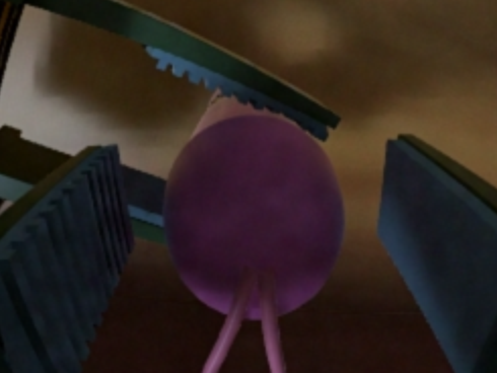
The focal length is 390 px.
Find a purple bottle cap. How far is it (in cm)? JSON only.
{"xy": [278, 230], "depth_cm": 5.5}
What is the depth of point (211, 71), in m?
0.080
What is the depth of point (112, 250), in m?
0.073
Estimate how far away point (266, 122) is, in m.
0.071
